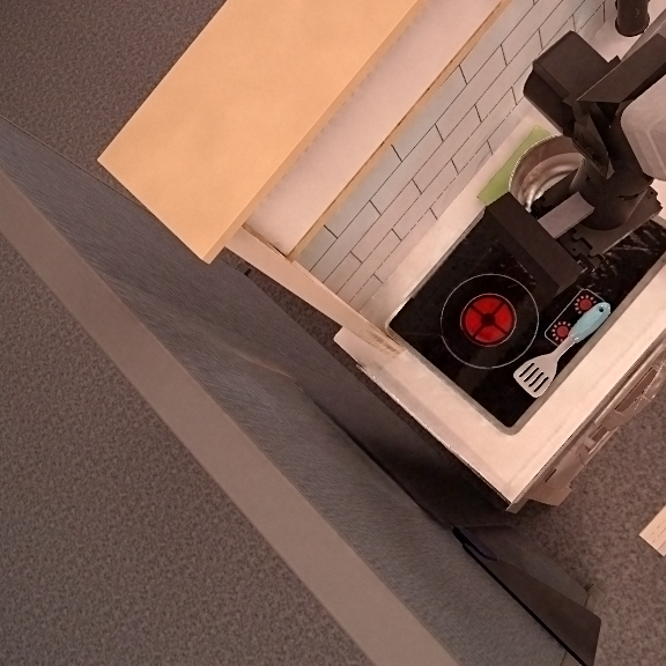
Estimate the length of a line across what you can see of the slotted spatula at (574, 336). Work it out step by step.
Physical span ~ 12.4 cm
Edges: (522, 388), (608, 303)
Apparent span = sqrt((608 - 522)**2 + (388 - 303)**2) = 121 px
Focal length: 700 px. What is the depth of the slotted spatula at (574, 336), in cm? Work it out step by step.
Distance = focal length * physical span / apparent span = 700 * 12.4 / 121 = 71.7 cm
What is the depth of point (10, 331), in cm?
188.5
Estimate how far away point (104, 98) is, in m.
1.973
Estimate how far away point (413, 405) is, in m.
0.783
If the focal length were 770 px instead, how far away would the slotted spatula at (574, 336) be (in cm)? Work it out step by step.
Distance = focal length * physical span / apparent span = 770 * 12.4 / 121 = 78.9 cm
